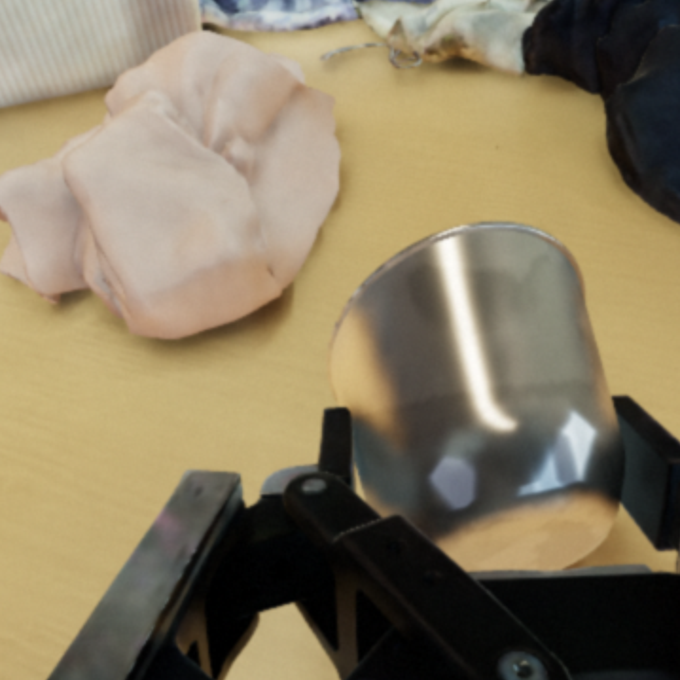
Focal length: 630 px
| the cream cloth seen at (483,16)-point (662,69) closer to camera | point (662,69) |
| more distant of point (374,451) / point (76,398) | point (76,398) |
| direct distance point (662,69)–the cream cloth seen at (483,16) | 182 mm |
| point (571,309) camera depth | 143 mm |
| depth to point (148,245) | 283 mm |
